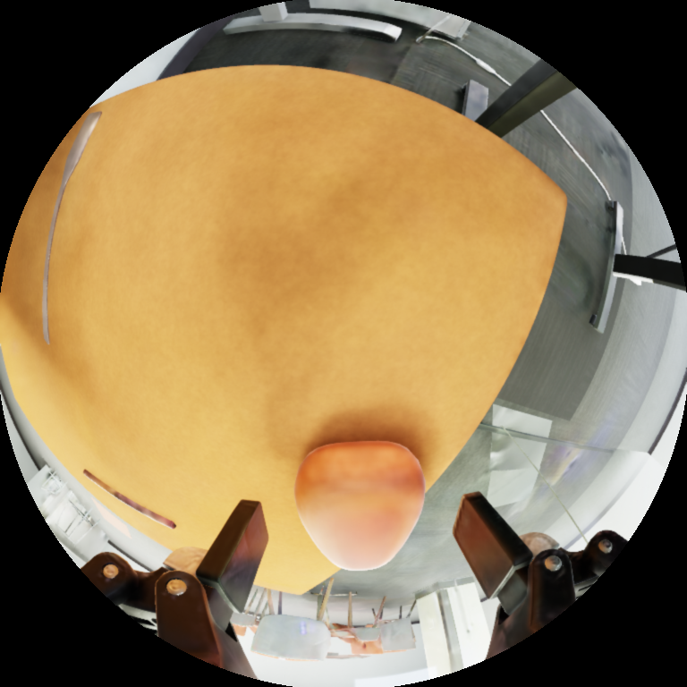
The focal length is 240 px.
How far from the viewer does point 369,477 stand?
6.3 cm

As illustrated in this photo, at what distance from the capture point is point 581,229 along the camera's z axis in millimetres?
500

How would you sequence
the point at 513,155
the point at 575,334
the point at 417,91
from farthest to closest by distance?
the point at 575,334 → the point at 417,91 → the point at 513,155

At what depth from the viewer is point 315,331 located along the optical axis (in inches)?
2.63

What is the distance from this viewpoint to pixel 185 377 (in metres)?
0.072

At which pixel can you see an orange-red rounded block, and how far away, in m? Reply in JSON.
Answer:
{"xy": [348, 518], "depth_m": 0.064}

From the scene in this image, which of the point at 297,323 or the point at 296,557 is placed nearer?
the point at 297,323

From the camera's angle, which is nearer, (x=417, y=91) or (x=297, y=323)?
(x=297, y=323)

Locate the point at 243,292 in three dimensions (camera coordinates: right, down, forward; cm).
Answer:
(-2.9, -1.4, 6.3)

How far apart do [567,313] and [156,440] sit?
3.501ft

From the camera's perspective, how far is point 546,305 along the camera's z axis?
1.968 feet

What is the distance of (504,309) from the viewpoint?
64 mm

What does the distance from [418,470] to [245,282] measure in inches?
3.13

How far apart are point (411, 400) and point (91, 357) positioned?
5.84 inches

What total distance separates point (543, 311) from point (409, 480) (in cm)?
86.5

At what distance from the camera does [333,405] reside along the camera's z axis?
7.4 cm

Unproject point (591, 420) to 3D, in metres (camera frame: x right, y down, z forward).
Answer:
(1.402, 0.437, 0.772)

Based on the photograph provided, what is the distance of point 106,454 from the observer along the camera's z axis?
0.095m
